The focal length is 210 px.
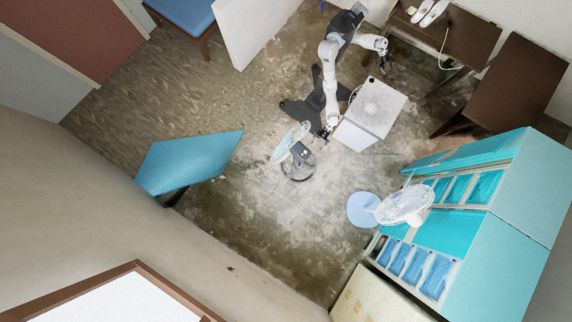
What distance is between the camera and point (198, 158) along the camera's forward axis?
249.3 cm

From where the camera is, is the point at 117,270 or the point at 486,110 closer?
the point at 117,270

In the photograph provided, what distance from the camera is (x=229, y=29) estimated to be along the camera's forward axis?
208.8 centimetres

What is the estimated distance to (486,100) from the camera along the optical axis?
77.22 inches

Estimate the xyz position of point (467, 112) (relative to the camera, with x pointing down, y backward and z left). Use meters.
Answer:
(-0.452, -1.936, -1.708)

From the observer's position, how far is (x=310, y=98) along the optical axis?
8.392ft

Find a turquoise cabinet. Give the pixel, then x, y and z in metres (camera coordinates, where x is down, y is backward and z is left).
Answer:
(500, 139), at (-0.154, -1.487, -1.554)

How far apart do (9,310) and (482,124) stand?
10.127ft

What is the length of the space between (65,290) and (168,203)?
1.682 meters

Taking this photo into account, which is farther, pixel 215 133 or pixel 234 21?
pixel 215 133

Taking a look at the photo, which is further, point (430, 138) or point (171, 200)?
point (430, 138)

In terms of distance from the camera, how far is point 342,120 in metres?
2.076

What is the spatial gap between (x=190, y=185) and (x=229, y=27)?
1.765 m

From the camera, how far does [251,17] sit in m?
2.259

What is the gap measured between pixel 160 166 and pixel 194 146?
45.5cm

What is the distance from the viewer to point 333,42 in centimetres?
143.3

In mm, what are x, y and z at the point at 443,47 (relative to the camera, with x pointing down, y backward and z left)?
(-1144, -2070, -1586)

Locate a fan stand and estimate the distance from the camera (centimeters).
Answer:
(301,156), 158.1 centimeters

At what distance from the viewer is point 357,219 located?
2376 millimetres
